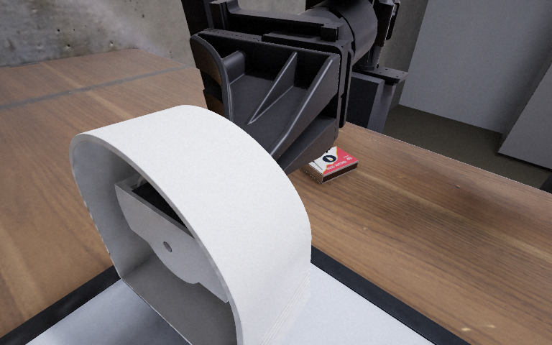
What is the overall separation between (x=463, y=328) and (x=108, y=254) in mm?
253

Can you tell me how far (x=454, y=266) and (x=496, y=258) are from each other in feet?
0.131

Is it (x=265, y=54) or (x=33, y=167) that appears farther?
(x=33, y=167)

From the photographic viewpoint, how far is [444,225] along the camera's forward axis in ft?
0.823

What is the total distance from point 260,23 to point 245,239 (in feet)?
0.511

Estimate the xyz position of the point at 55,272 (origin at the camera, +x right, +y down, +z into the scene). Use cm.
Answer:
(-15.6, 7.1, 19.5)

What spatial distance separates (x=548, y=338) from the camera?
0.174 m

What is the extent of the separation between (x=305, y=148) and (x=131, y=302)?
5.61 inches

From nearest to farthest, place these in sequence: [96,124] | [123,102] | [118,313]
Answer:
[118,313]
[96,124]
[123,102]

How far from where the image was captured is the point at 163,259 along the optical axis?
0.103m

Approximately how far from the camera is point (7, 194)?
25.7 centimetres

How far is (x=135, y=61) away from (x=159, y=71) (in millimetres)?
101

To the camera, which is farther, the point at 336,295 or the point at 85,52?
the point at 85,52

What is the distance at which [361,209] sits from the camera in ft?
0.862

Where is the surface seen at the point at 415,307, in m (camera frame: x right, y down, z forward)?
(0.094, 0.092, 0.186)

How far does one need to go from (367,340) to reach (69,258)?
0.702 feet

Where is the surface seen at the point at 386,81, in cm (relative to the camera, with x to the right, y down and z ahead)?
(24.6, -20.2, 61.3)

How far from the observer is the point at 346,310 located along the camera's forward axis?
17.2 cm

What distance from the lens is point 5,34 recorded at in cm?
53.7

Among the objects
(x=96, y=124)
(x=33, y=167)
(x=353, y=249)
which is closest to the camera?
(x=353, y=249)

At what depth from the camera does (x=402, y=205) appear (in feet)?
0.885

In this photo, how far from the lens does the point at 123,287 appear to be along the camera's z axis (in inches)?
6.99
